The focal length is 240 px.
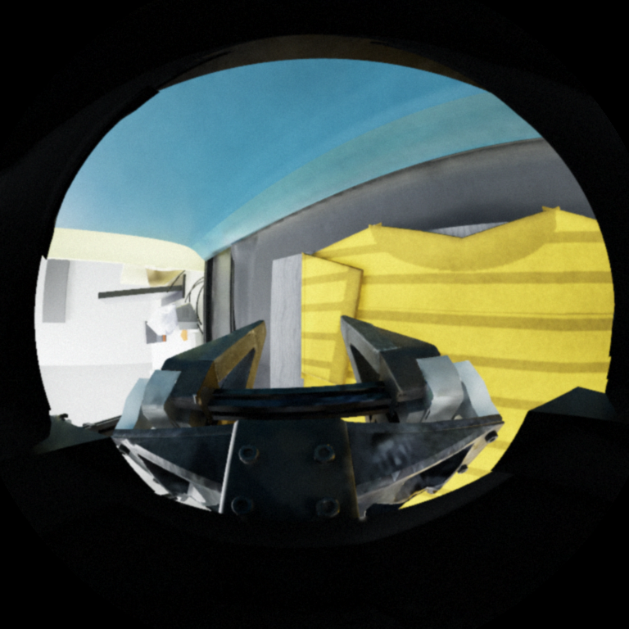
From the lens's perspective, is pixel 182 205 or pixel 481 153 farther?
pixel 182 205

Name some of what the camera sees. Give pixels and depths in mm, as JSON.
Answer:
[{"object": "monitor", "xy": [113, 296], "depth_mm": 659}]

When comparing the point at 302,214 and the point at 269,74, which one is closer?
the point at 269,74

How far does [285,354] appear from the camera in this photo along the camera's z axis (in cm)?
26.9

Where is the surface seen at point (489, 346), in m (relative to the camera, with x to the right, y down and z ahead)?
(0.113, 0.020, 0.129)

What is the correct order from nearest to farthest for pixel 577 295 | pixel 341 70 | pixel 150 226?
pixel 577 295 < pixel 341 70 < pixel 150 226

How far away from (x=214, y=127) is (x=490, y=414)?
1.134 feet

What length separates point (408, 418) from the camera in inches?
3.01

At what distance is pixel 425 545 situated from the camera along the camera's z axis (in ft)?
0.059

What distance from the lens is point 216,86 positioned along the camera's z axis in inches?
5.91

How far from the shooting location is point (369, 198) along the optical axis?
0.309m

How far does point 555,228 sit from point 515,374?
0.099 metres

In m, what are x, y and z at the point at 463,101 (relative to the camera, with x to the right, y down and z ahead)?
(0.153, -0.217, 0.146)

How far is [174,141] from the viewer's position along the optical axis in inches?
8.51

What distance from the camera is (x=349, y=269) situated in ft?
0.661

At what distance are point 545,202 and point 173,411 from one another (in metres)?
0.342

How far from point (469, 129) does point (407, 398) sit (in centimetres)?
28.0

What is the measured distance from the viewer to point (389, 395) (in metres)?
0.083
